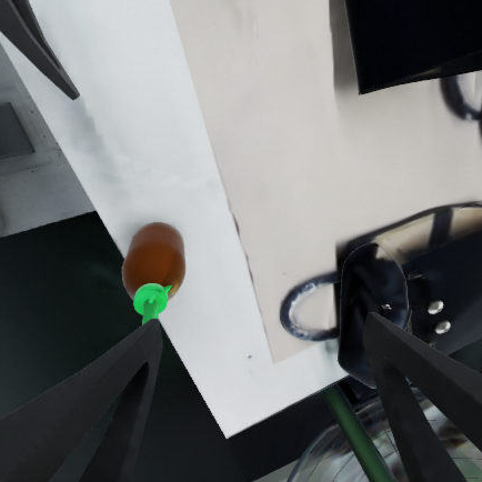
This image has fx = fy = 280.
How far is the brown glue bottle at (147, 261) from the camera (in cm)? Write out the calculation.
Actual size ≈ 5.7 cm
Opposite edges: (123, 261), (185, 261)
Size in pixels = 185 - 123 = 62 px
Distance from the camera = focal length * actual size / size in pixels = 280 * 5.7 / 62 = 25.7 cm
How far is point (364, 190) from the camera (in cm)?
37.8
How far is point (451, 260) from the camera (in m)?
0.39
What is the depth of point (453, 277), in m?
0.40
